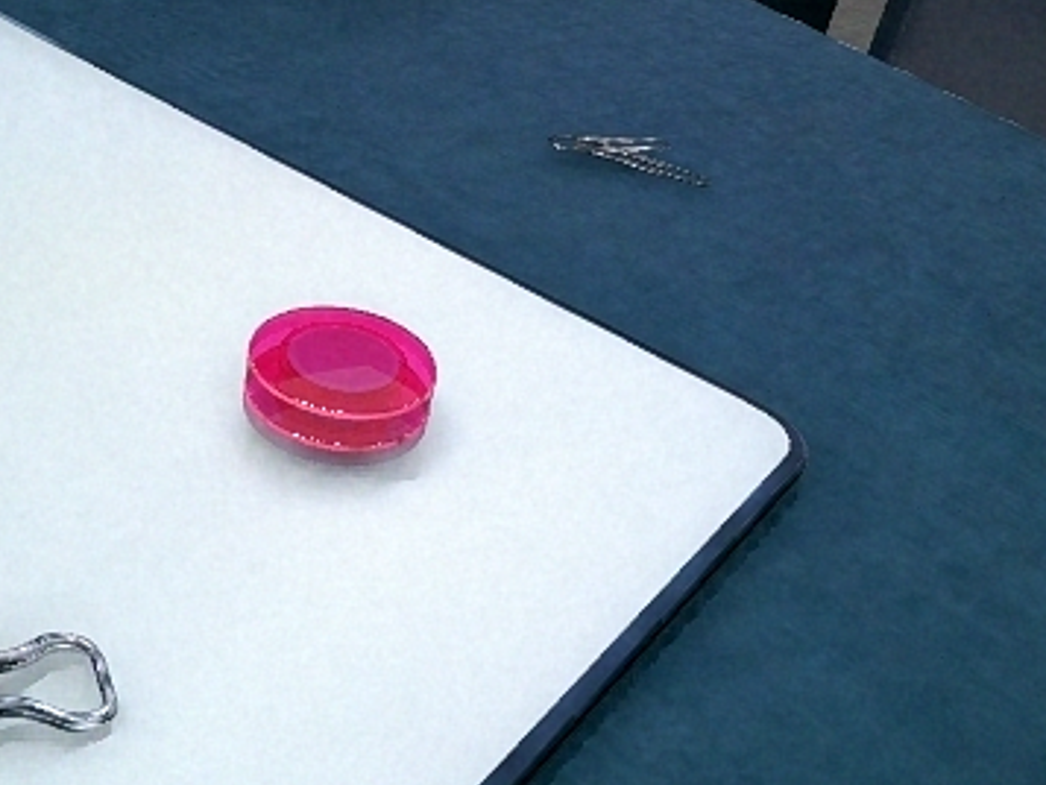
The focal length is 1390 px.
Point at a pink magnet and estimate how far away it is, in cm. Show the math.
Location: (338, 352)
Edges: (246, 358), (436, 382)
Span in pixels = sqrt((436 - 246)^2 + (382 - 358)^2) = 192 px
True span: about 3.0 cm
Distance = focal length * true span / span in pixels = 1390 * 3.0 / 192 = 21.7 cm
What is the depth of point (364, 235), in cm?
28.1
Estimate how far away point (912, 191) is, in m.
0.37
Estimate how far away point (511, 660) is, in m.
0.20
